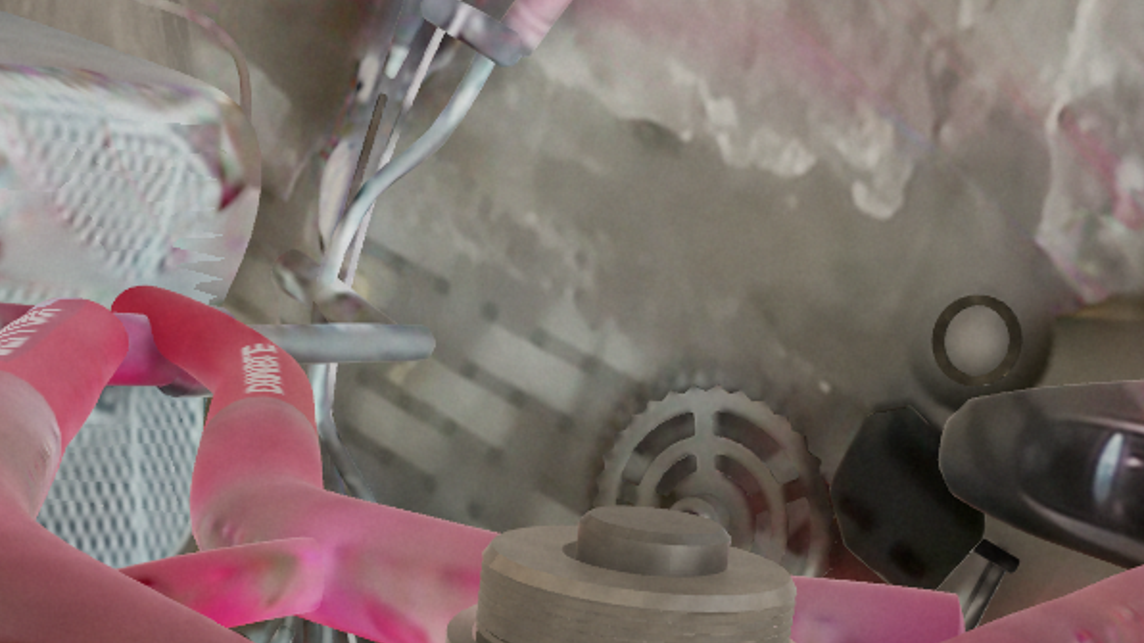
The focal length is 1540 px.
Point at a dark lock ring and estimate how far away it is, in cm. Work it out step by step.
Pixel: (939, 325)
Edge pixels: (931, 340), (1023, 340)
Size in the image = 1023 - 931 = 92 px
Real size ≈ 4.5 cm
Distance from the camera = focal length · real size / size in the image = 1540 · 4.5 / 92 = 75.3 cm
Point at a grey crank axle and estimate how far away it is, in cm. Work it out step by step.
Pixel: (601, 526)
Edge pixels: (577, 533), (728, 550)
Size in the image = √((728 - 577)² + (550 - 533)²) = 152 px
Real size ≈ 1.6 cm
Distance from the camera = focal length · real size / size in the image = 1540 · 1.6 / 152 = 16.2 cm
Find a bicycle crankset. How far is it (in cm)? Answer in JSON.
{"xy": [695, 490], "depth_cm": 82.5}
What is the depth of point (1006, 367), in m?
0.737
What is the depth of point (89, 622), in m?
0.196
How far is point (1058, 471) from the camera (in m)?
0.621
